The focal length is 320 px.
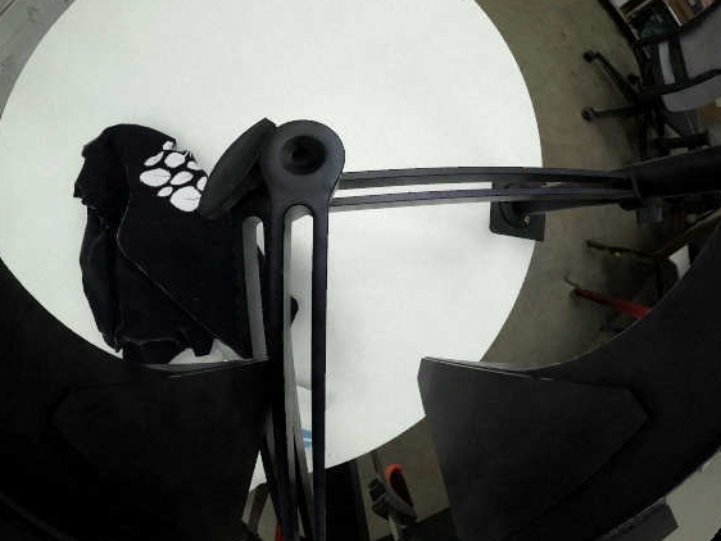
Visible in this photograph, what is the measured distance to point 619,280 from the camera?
1.191 metres

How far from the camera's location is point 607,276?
3.868ft

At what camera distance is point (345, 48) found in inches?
12.51

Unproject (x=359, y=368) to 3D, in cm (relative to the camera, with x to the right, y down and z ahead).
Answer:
(0.0, 11.1, 34.8)

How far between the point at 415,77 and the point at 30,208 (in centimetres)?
57.2

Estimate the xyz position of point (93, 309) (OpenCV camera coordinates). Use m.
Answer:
(-0.289, 0.046, 0.258)

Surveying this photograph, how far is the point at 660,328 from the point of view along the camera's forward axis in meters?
0.022

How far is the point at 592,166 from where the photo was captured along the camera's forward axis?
113.7cm

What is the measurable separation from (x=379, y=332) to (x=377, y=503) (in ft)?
0.645

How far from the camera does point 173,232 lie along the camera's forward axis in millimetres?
253

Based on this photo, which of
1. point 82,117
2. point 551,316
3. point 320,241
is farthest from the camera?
point 551,316

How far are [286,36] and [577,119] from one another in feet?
4.667

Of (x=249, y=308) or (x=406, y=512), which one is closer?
(x=249, y=308)

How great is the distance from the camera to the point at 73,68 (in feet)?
0.878

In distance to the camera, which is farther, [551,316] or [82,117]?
[551,316]

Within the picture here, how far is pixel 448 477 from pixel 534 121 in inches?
17.00

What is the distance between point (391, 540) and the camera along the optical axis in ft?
0.836
